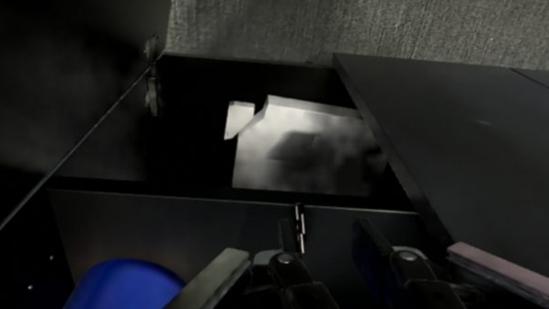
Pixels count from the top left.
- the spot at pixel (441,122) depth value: 37.7 centimeters
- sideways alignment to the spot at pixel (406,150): 10.7 centimeters right
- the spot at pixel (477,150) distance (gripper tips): 23.8 centimeters
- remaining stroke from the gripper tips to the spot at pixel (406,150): 14.6 centimeters
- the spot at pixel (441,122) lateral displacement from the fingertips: 17.4 centimeters right
